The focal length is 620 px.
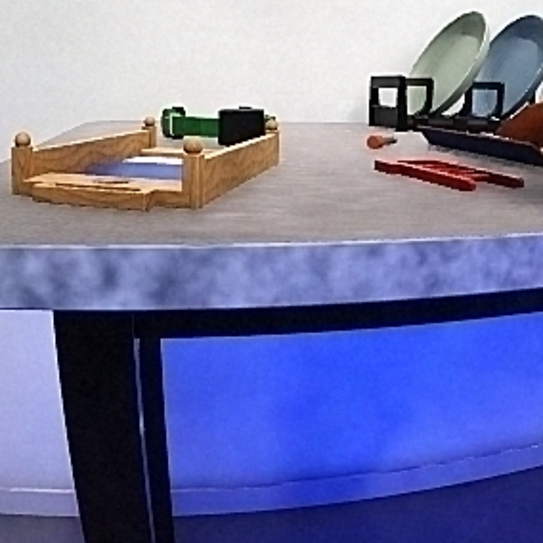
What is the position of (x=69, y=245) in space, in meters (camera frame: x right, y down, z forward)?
(-0.073, -0.008, 0.218)

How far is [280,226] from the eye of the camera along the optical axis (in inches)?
10.10

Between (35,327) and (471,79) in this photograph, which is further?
(35,327)

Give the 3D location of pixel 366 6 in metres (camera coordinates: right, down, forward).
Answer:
(0.155, -0.431, 0.946)

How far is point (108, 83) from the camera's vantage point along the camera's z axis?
919 millimetres

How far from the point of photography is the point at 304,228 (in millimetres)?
254

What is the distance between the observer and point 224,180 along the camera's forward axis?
323mm

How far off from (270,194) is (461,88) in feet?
1.790

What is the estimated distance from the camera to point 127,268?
222 millimetres

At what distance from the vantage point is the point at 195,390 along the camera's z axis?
3.598 ft

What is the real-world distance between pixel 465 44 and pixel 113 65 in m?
0.545

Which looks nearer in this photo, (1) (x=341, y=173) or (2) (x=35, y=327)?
(1) (x=341, y=173)

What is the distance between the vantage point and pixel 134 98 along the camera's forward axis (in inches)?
36.74

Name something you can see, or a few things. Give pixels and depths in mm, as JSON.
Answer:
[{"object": "ladder", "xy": [394, 165], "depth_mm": 407}, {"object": "black plate rack", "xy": [379, 113], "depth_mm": 874}, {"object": "green plate", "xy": [467, 33], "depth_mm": 862}, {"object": "headphones", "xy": [228, 130], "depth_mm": 564}]

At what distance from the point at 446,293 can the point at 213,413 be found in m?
0.922

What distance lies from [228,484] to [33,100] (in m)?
0.782

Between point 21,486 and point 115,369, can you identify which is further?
point 21,486

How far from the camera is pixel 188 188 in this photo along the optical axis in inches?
11.13
